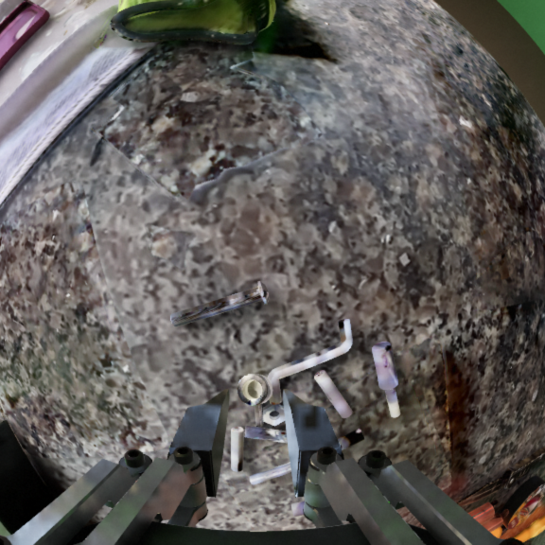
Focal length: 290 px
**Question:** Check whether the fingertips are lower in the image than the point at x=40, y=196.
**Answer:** Yes.

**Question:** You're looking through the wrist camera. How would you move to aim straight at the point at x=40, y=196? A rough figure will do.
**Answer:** 14 centimetres left and 11 centimetres up, then it's aligned.

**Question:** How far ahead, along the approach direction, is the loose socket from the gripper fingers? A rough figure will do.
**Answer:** 1 centimetre in the pointing direction.

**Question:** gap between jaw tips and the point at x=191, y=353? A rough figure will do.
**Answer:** About 4 centimetres from the point at x=191, y=353.

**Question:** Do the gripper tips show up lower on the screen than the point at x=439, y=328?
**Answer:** Yes.

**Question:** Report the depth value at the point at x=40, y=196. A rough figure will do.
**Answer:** The camera is 14 centimetres from the point at x=40, y=196.

